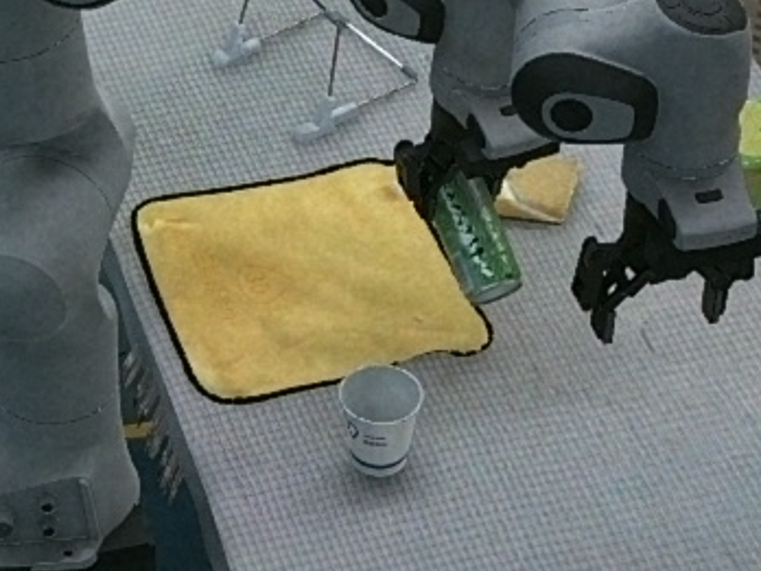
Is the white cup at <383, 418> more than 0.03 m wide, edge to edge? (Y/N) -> Y.
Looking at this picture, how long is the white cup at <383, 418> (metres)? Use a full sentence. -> Along its longest axis, the white cup at <383, 418> measures 0.10 m.
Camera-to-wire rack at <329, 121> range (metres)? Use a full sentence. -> The estimated depth of the wire rack at <329, 121> from the camera is 3.23 m.
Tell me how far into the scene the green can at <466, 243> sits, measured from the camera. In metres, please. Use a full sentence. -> The distance from the camera to the green can at <466, 243> is 2.96 m.
